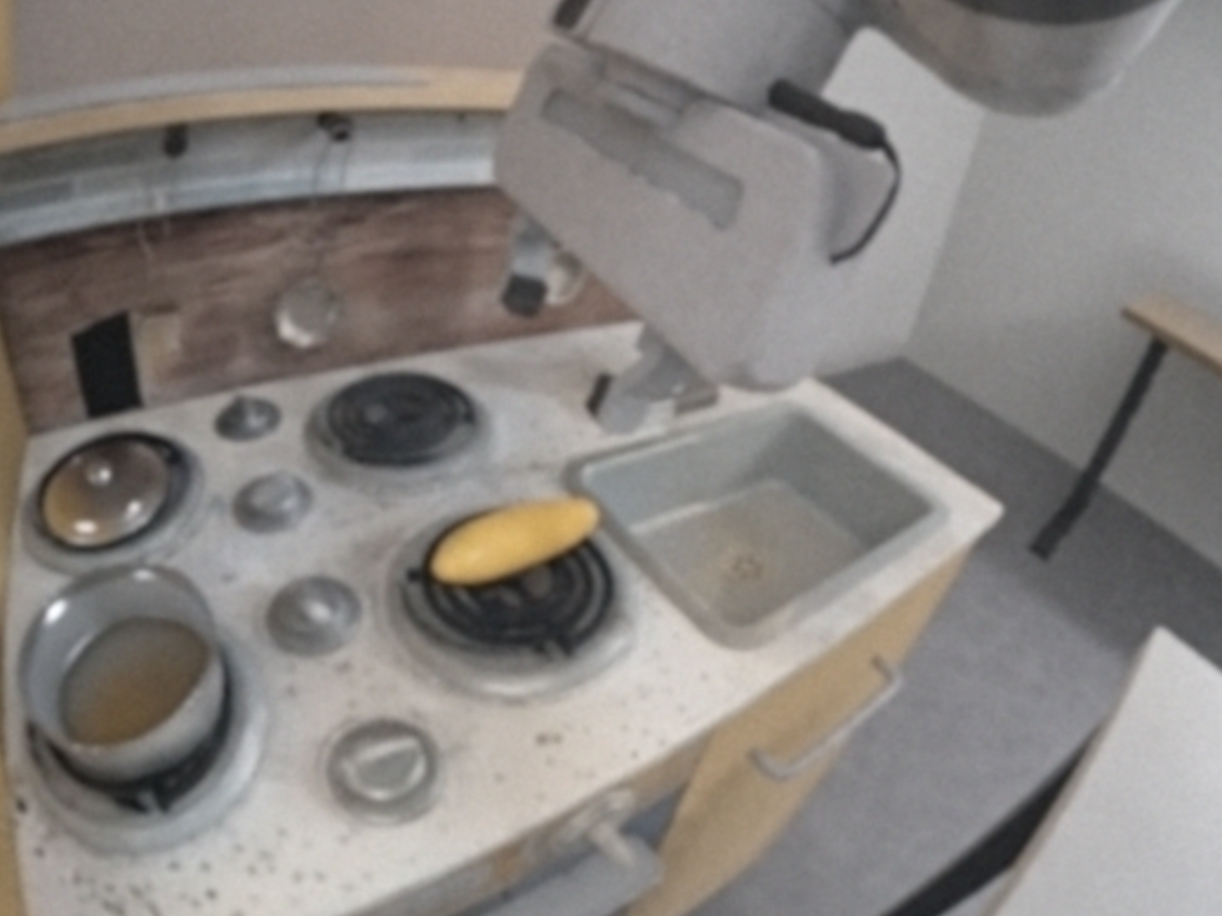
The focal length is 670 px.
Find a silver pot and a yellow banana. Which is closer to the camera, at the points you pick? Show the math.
Silver pot: pixel (147, 655), depth ≈ 20.4 cm
Yellow banana: pixel (462, 561), depth ≈ 28.1 cm
Comparison: 20.4 < 28.1
Closer to the camera: silver pot
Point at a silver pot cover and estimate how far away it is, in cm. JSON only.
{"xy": [90, 507], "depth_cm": 25.1}
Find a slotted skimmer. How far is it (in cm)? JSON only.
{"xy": [297, 309], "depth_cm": 39.0}
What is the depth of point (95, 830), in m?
0.14
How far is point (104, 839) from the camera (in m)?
0.14
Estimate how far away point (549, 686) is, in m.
0.28
